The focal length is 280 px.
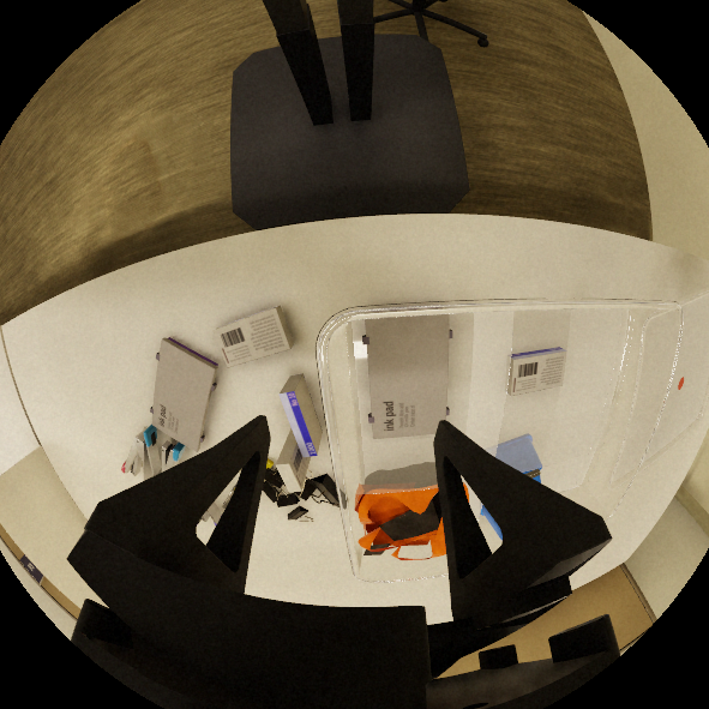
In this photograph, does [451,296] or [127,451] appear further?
[127,451]

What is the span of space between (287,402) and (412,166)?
2.124 feet

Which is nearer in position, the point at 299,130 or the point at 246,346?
the point at 246,346

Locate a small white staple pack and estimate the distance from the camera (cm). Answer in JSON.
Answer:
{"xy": [290, 467], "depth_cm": 16.8}

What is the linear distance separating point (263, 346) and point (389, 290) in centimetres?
9.4

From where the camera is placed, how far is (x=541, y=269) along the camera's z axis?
0.566 ft

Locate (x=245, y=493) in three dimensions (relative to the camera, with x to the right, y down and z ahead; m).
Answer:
(-0.040, 0.052, 0.090)

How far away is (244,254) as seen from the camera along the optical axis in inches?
7.01

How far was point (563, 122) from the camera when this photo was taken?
0.64m

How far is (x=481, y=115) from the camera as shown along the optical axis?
26.94 inches

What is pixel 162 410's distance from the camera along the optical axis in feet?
0.69

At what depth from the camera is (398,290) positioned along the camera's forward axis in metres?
0.18

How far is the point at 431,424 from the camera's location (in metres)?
0.20

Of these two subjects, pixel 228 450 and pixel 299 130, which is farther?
pixel 299 130

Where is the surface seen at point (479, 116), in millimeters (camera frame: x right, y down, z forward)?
(455, -857, 687)

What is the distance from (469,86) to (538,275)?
3.568 ft

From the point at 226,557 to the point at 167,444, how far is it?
0.21 m

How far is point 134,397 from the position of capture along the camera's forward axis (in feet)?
0.73

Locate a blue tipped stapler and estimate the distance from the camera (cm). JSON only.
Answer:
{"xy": [169, 456], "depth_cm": 21.9}
